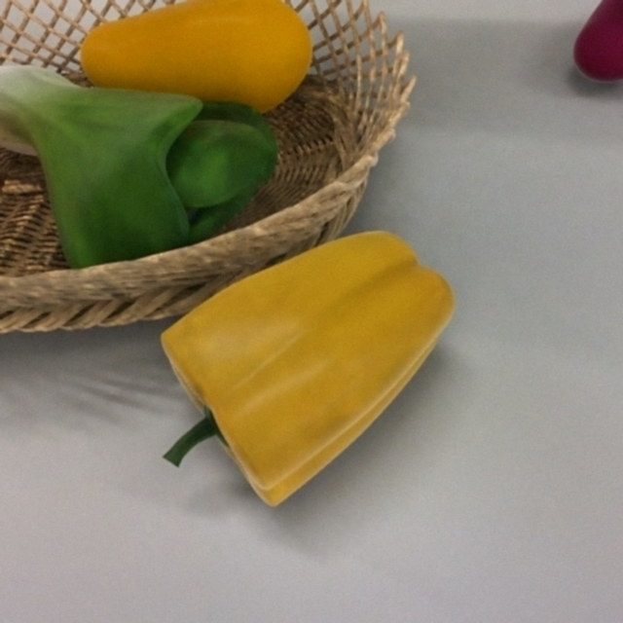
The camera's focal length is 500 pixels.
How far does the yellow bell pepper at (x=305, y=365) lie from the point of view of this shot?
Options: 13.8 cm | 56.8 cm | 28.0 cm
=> 13.8 cm
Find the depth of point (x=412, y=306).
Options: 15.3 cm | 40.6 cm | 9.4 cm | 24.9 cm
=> 15.3 cm
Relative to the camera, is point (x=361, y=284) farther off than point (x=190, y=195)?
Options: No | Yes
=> No
